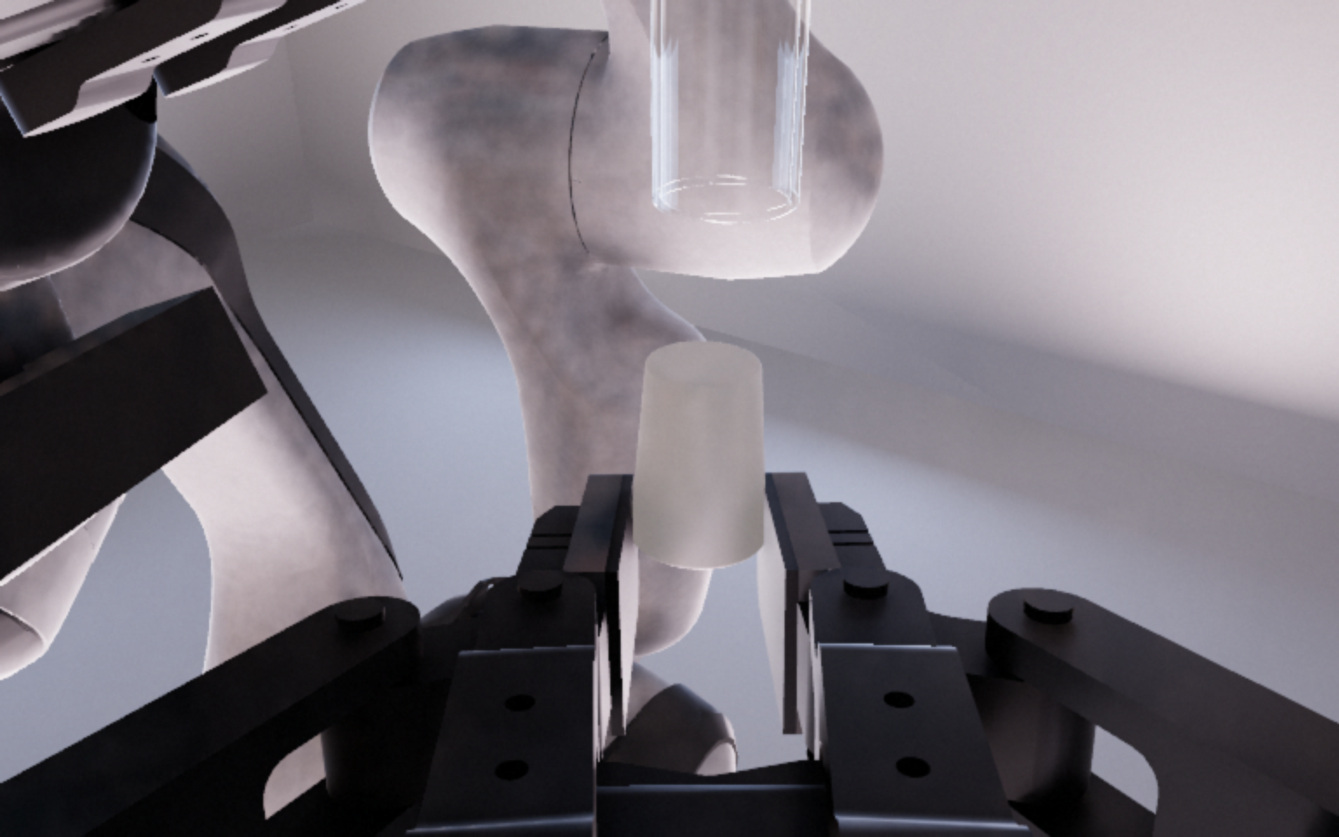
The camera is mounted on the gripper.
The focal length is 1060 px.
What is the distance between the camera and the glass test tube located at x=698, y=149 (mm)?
121
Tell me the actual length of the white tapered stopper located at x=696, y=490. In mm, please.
32
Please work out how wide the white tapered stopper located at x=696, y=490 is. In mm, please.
17
